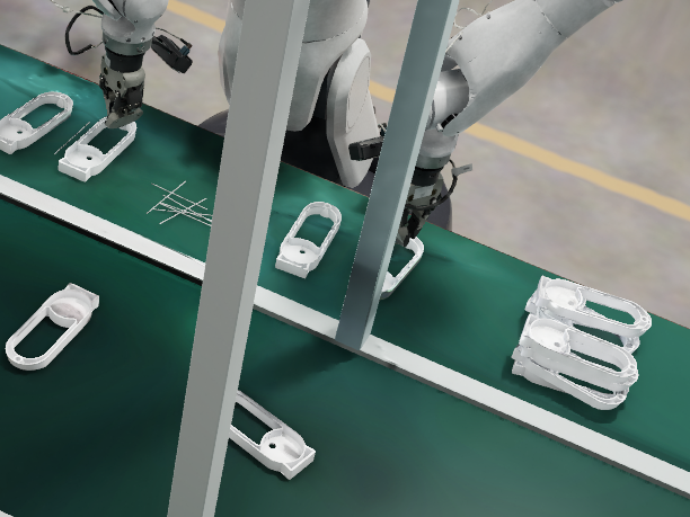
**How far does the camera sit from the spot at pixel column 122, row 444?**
185 centimetres

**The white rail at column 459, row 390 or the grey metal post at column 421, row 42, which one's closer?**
the grey metal post

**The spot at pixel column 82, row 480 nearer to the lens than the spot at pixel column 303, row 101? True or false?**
true

